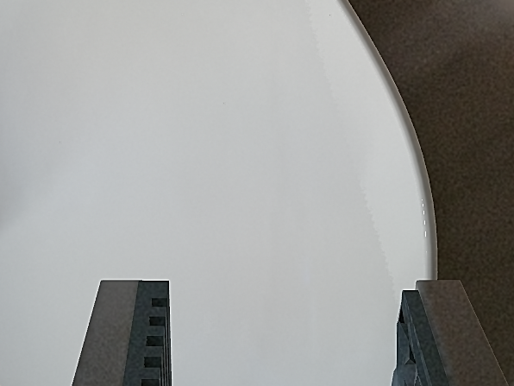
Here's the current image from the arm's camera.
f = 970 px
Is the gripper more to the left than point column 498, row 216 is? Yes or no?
Yes.
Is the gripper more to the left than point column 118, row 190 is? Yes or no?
No.
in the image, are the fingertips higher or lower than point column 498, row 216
Lower.
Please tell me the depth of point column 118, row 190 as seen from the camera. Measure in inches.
10.9
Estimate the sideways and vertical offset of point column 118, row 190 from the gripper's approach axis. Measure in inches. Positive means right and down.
-1.5, 1.8
